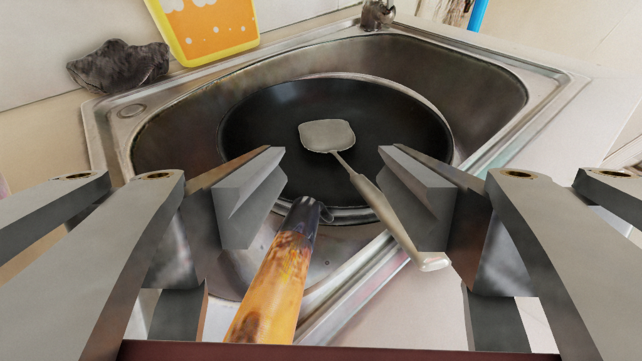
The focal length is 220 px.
Between the surface at (399, 41) and the surface at (55, 167), the one lying at greater depth is the surface at (399, 41).
The actual distance between the metal spatula @ (321, 138) and the metal tap @ (373, 9) is close to 26.5 centimeters.
The camera depth at the metal tap @ (373, 9) is 41.5 centimeters.
Comparing the metal spatula @ (321, 138) with the surface at (625, 4), the object at greater depth is the surface at (625, 4).
The camera's distance to the surface at (375, 167) comes out to 36.2 centimeters.
The photo places the surface at (113, 46) at a depth of 28.9 centimeters.
Measured from the camera, the surface at (297, 109) is 43.5 centimeters away.
From where the picture was taken, the surface at (468, 131) is about 41.1 centimeters away.
